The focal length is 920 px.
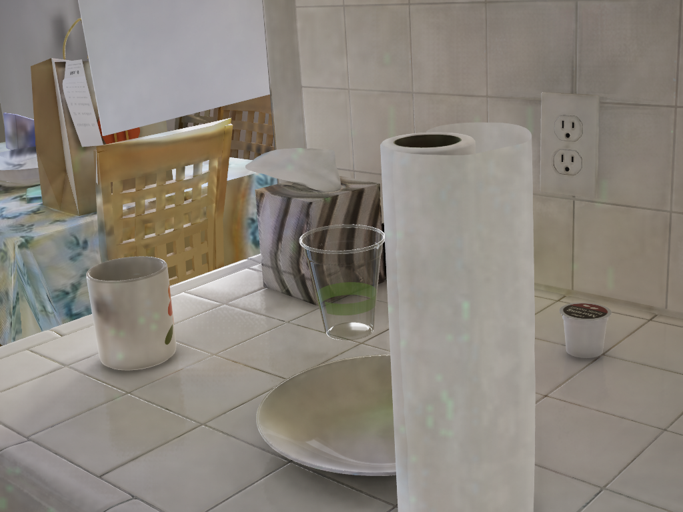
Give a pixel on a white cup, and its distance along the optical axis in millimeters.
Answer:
(147,341), 951 millimeters

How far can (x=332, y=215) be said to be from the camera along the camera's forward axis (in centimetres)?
109.5

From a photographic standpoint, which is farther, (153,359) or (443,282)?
(153,359)

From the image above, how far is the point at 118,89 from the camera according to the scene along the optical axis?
3.881 feet

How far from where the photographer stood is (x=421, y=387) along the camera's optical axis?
594 millimetres

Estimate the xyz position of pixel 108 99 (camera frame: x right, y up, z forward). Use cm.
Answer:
(-29.7, 20.0, 117.3)

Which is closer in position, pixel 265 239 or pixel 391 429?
pixel 391 429

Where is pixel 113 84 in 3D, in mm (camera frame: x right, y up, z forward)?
(-291, 219, 1176)

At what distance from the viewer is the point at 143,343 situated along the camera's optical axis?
3.117 ft

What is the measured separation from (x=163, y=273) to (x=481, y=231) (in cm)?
48.3

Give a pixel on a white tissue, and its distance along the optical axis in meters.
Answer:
(297,170), 1.171 meters

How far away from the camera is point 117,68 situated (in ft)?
3.863

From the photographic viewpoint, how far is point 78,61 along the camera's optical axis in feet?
7.593

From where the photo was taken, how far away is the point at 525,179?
1.865ft

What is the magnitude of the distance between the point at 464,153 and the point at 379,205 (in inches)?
23.09

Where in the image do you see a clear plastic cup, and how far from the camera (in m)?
(353, 265), 0.957 m

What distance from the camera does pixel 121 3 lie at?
116.7cm

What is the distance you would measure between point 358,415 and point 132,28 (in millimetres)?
633

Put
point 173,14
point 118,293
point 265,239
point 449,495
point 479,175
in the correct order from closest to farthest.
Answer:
point 479,175 → point 449,495 → point 118,293 → point 265,239 → point 173,14

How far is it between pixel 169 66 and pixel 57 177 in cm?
131.6

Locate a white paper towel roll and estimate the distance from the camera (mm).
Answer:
(458, 171), 540 mm
